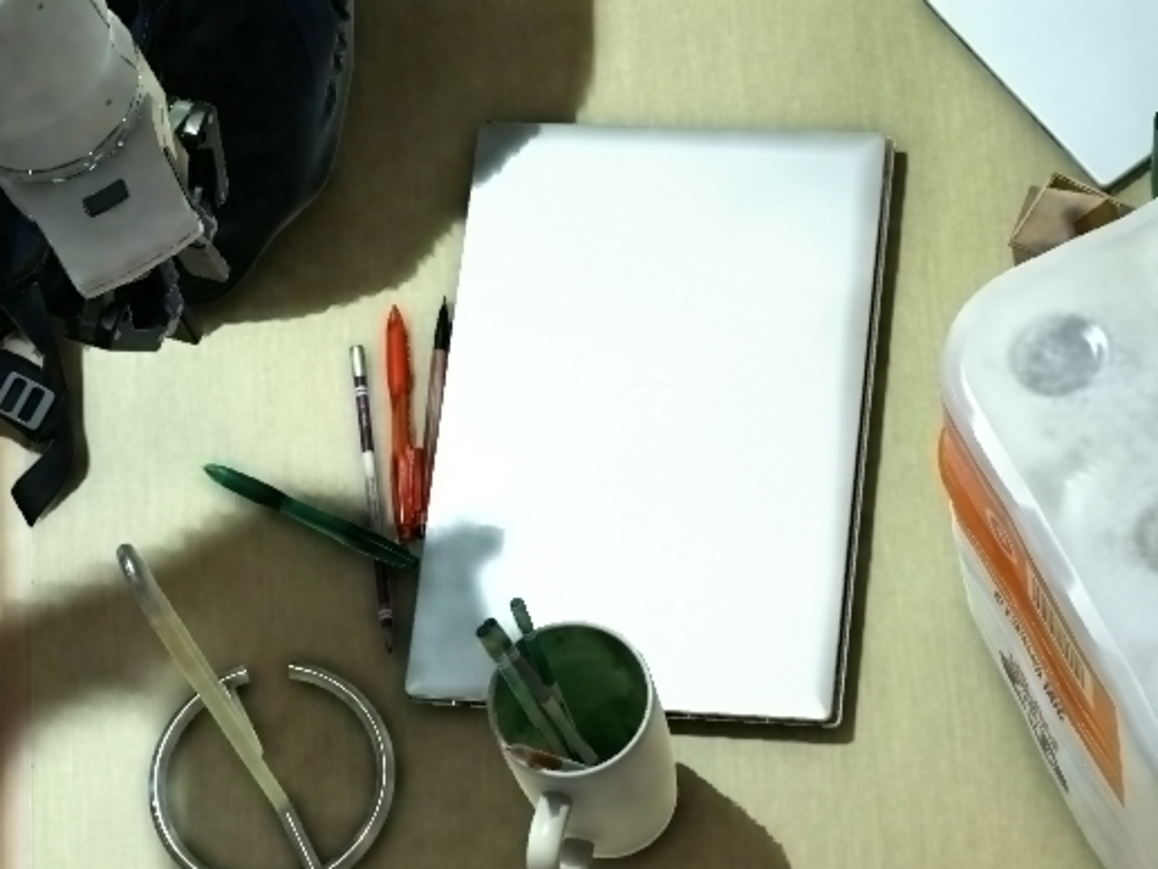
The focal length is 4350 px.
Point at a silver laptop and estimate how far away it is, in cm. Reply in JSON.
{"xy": [650, 305], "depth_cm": 238.8}
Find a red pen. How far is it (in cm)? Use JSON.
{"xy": [402, 514], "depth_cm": 238.1}
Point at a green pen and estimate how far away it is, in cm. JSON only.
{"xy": [267, 498], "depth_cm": 240.0}
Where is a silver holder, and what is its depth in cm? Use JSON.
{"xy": [146, 594], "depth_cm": 206.1}
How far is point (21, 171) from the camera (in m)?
1.96
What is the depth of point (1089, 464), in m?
2.01
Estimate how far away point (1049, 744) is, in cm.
221.5
